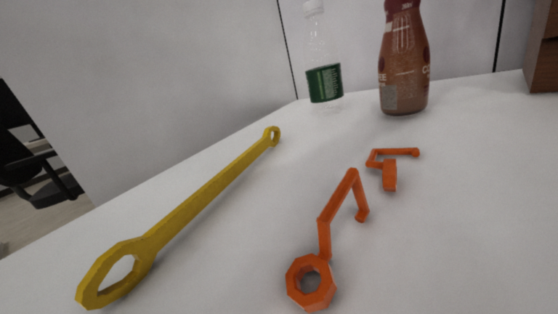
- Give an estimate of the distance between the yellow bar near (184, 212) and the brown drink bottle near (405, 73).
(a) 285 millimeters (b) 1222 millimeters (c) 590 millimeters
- (a)
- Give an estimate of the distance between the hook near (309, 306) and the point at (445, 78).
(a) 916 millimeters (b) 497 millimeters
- (b)
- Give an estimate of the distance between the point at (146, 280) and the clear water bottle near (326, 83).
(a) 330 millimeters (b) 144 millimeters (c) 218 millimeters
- (a)
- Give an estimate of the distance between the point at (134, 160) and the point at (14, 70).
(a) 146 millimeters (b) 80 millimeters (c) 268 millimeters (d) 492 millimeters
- (a)
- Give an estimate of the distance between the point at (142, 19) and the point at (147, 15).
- 11 millimeters.
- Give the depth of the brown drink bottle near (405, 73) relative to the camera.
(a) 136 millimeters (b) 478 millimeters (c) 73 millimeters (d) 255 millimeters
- (d)
